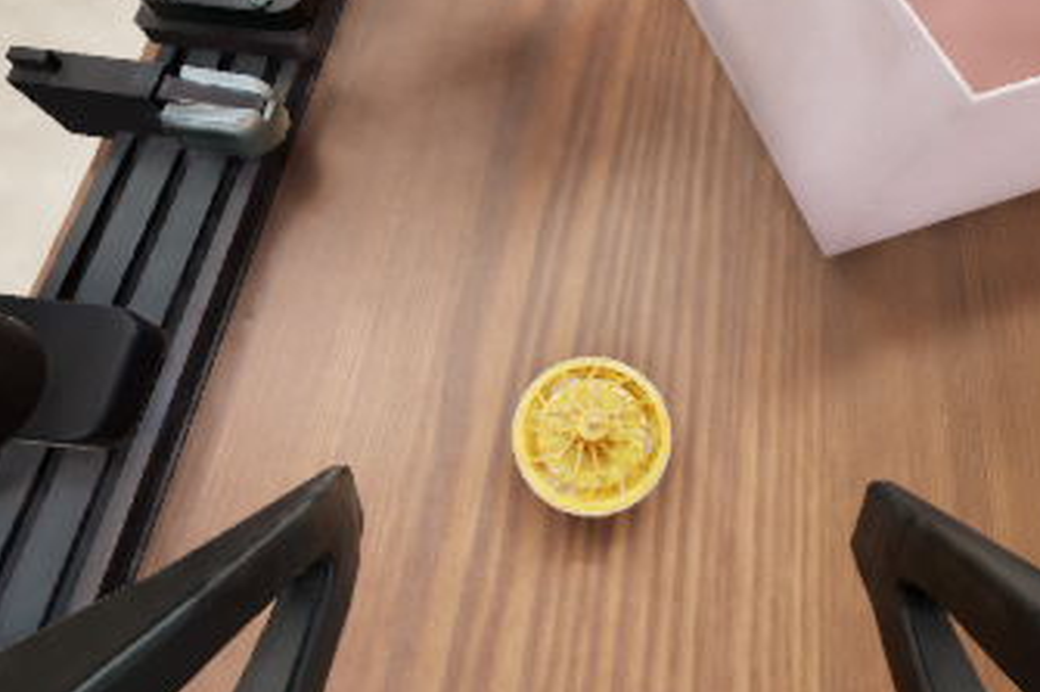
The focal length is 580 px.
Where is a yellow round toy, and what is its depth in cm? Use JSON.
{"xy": [563, 423], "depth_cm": 18.7}
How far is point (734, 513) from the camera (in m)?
0.202
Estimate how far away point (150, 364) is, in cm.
19.4
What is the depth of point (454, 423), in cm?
21.1
